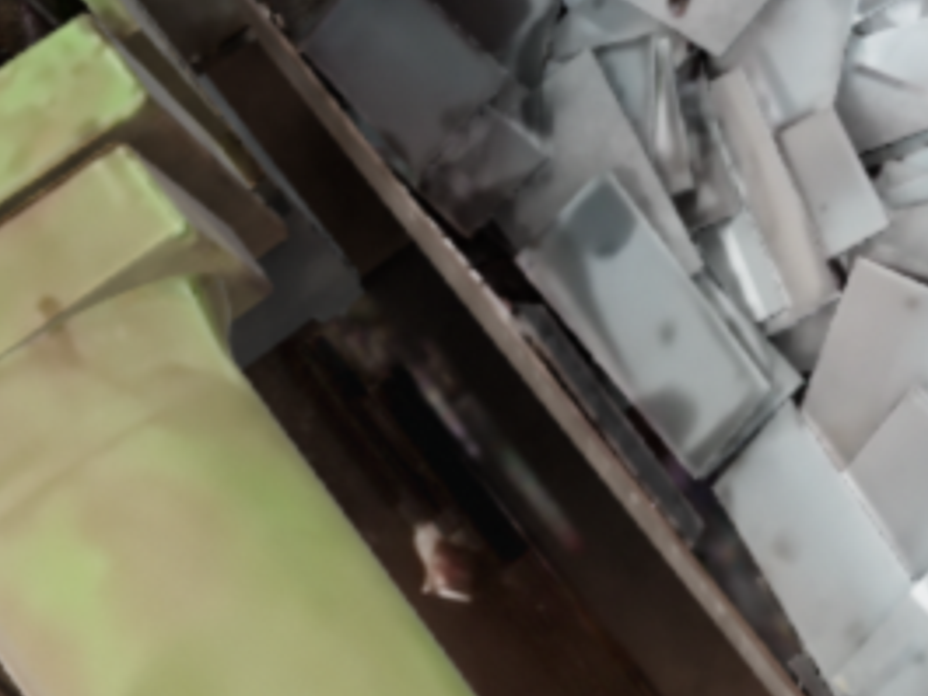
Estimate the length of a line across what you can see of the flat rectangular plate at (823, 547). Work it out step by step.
Real span ≈ 5.0 cm
Edges: (767, 581), (871, 519)
Span in pixels = √((871 − 767)² + (581 − 519)²) = 121 px
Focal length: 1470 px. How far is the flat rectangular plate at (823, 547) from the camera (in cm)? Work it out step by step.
Distance from the camera = focal length × real span / span in pixels = 1470 × 5.0 / 121 = 60.7 cm
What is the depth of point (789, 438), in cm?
58.3
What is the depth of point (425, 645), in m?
0.494
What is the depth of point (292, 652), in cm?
45.7
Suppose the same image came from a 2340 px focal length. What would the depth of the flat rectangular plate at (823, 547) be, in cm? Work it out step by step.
Distance from the camera = focal length × real span / span in pixels = 2340 × 5.0 / 121 = 96.7 cm
